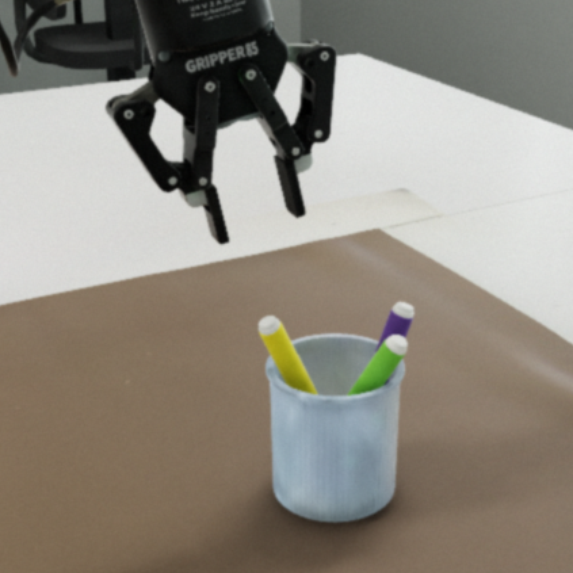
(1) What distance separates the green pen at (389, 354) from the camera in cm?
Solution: 67.9 cm.
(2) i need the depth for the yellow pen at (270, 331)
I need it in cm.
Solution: 69.5 cm.
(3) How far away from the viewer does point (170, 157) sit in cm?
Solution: 145.5 cm.
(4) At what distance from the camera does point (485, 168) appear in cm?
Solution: 140.7 cm.
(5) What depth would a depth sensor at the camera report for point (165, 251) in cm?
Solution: 115.6 cm.
